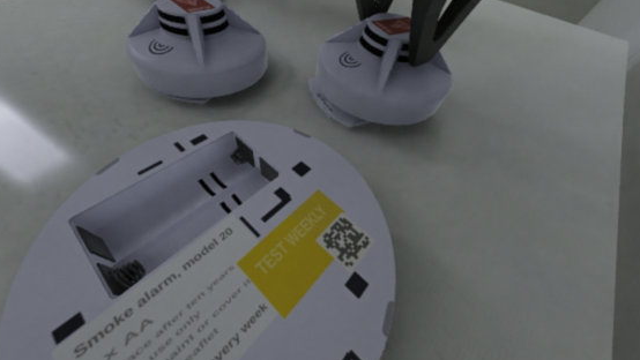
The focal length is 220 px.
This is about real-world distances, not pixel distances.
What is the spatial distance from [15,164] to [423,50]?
22.5 centimetres

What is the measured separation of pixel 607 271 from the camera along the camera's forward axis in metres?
0.121

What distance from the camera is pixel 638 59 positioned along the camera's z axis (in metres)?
0.390

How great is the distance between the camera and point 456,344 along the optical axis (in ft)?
0.295

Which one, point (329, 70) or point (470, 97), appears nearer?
point (329, 70)

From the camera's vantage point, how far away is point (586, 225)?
0.448ft

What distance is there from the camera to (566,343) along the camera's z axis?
98 mm

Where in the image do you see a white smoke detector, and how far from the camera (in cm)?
(380, 43), 13.2 cm

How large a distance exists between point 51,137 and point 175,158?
0.365 ft

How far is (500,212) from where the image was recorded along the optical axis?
132 mm

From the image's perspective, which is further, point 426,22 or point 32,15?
point 32,15

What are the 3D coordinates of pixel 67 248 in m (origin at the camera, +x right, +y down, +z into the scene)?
(-0.065, 0.017, 0.050)

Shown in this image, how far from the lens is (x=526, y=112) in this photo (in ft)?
0.663

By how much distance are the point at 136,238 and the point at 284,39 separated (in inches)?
8.86

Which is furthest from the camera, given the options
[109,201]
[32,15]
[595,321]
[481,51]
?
[481,51]

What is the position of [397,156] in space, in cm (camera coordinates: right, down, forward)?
(5.0, -1.6, 14.6)

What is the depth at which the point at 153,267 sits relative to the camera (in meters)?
0.064

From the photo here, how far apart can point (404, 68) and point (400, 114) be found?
0.095 ft
